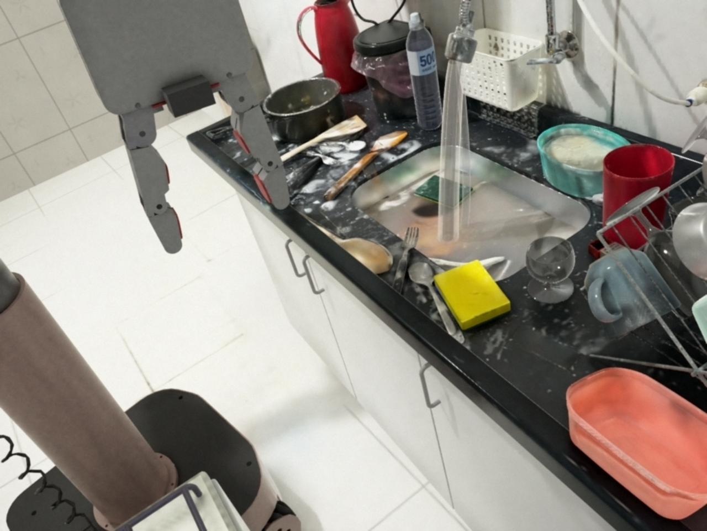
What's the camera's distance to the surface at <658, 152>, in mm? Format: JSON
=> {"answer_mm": 863}
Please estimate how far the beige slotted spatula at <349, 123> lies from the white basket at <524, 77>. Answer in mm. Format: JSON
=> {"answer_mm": 426}
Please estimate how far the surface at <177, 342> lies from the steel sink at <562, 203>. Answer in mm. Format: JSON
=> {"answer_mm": 1476}
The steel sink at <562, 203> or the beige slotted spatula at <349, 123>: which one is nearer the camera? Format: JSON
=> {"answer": "steel sink"}
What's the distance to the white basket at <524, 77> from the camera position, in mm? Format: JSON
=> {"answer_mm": 1104}
